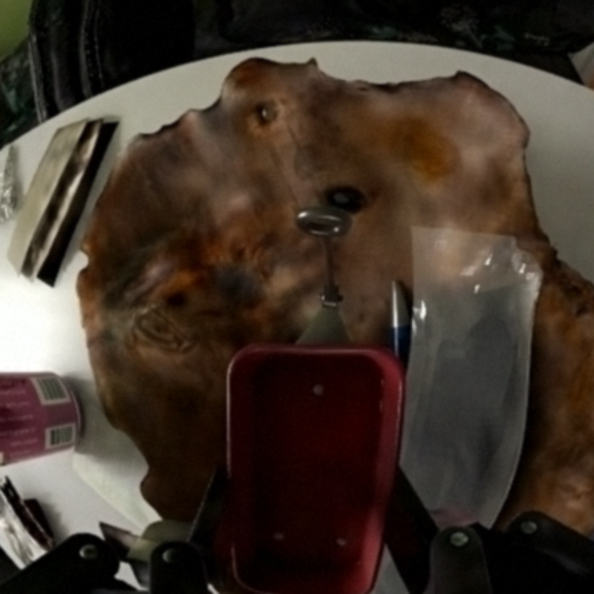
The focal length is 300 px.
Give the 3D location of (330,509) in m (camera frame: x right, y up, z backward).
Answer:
(0.012, -0.076, -0.087)

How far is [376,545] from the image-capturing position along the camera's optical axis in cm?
7.0

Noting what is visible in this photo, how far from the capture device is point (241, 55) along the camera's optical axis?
179 millimetres

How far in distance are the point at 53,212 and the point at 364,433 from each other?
27.9cm

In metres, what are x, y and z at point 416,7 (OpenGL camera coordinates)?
(0.236, 0.532, -0.327)

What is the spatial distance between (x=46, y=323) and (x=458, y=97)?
0.318 meters

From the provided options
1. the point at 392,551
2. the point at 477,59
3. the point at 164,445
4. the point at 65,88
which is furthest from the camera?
the point at 65,88

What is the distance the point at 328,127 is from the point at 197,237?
80 millimetres

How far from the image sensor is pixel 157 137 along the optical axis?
114mm

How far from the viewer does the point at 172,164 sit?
4.78 inches

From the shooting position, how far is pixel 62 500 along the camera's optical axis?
0.170 metres

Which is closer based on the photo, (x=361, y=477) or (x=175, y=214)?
(x=361, y=477)

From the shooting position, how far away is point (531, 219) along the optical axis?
0.084 meters

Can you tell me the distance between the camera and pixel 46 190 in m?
0.187

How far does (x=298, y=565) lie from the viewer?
0.085 meters

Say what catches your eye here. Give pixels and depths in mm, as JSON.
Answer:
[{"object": "soda can", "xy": [18, 414], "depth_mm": 115}]

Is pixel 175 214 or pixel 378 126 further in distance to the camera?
pixel 175 214

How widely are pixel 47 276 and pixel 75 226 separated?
0.053 metres
